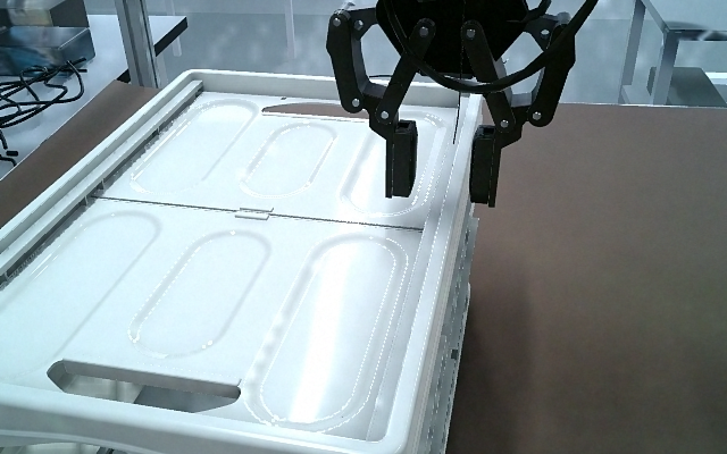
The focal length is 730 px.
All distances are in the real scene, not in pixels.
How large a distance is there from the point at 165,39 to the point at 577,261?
3.477ft

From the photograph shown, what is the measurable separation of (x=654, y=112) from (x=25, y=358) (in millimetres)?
1022

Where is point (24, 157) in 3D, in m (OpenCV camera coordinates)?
(-0.496, -0.102, 1.065)

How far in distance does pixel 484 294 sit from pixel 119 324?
0.45 m

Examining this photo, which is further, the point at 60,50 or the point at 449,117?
the point at 60,50

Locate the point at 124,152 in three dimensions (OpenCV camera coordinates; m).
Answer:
(-0.187, -0.058, 0.569)

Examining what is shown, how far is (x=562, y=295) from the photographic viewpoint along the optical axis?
2.521 feet

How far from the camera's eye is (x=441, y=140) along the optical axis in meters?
0.60

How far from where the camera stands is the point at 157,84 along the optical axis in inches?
52.34

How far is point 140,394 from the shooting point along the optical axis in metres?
0.64

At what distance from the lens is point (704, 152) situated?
1032mm

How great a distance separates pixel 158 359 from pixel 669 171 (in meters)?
0.81

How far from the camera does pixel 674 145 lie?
105.2 centimetres

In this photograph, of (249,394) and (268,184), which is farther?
(268,184)

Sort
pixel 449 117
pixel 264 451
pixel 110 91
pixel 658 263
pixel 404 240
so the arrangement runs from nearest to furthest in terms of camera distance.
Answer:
pixel 264 451, pixel 404 240, pixel 449 117, pixel 658 263, pixel 110 91

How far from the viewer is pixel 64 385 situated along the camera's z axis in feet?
1.75

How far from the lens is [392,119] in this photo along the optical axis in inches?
17.10

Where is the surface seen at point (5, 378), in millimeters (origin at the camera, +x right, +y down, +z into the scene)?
(-186, 79, 379)

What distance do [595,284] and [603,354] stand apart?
0.11m

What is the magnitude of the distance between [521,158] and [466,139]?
0.50 meters

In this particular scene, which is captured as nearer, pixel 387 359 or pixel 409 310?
pixel 387 359

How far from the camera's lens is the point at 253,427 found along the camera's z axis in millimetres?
321

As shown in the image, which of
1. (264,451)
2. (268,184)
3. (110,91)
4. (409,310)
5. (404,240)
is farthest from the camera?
(110,91)
